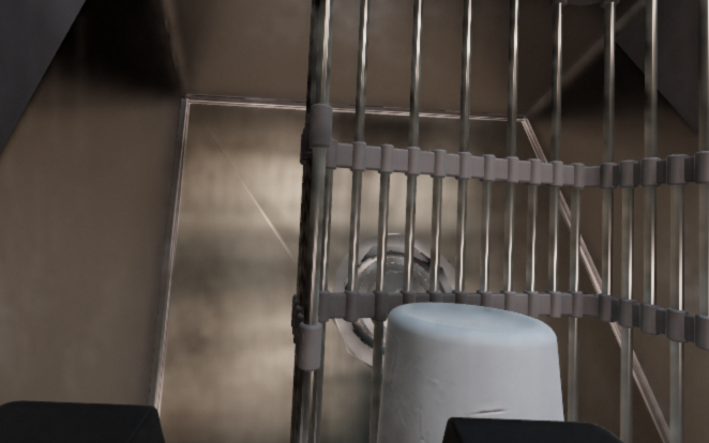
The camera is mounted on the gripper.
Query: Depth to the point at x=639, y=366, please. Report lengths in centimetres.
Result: 31.1 centimetres from the camera.
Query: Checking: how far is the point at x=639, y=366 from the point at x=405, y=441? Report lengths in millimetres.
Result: roughly 253 millimetres
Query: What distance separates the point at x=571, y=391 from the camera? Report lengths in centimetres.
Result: Somewhere near 25.7 centimetres.
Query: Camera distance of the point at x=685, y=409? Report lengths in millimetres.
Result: Maybe 285 millimetres.
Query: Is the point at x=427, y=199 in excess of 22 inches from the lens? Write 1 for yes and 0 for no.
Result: 0
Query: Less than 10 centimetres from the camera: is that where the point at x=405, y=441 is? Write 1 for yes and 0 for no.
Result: 0
